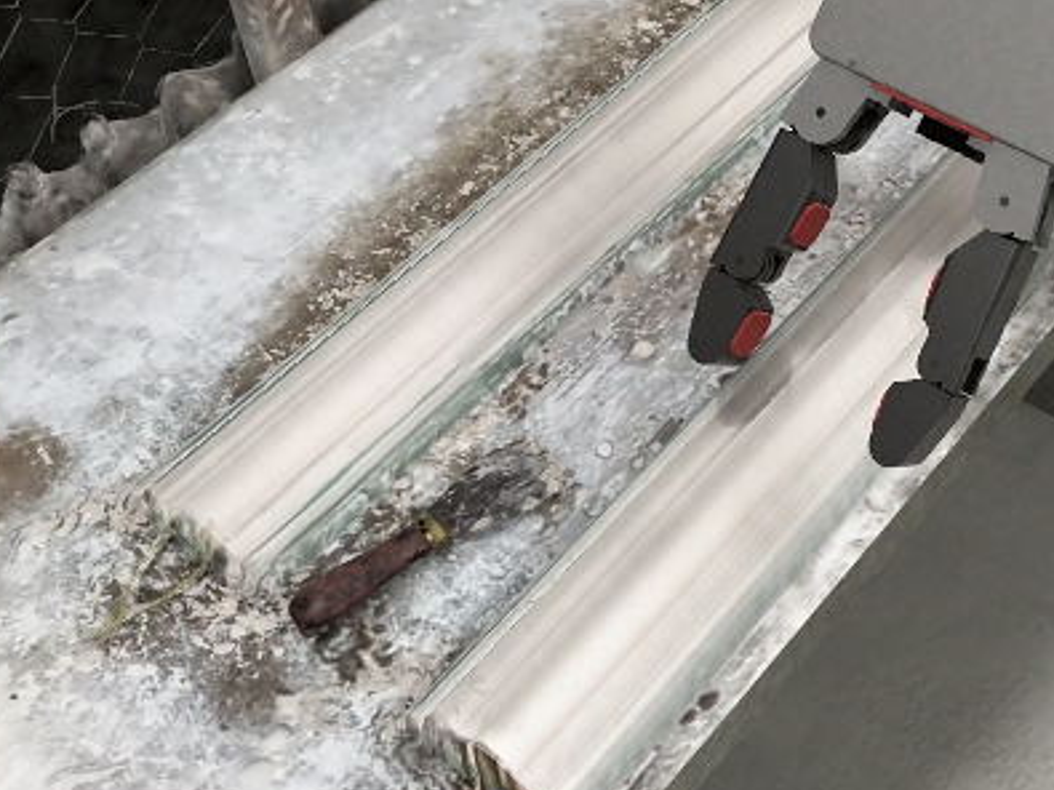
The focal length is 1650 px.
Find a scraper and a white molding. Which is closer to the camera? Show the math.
Scraper: pixel (465, 500), depth ≈ 105.6 cm
White molding: pixel (516, 687), depth ≈ 95.3 cm
Compare the depths: 95.3 < 105.6
Closer to the camera: white molding
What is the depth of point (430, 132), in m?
1.277
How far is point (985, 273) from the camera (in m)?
0.901
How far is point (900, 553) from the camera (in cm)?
207.5
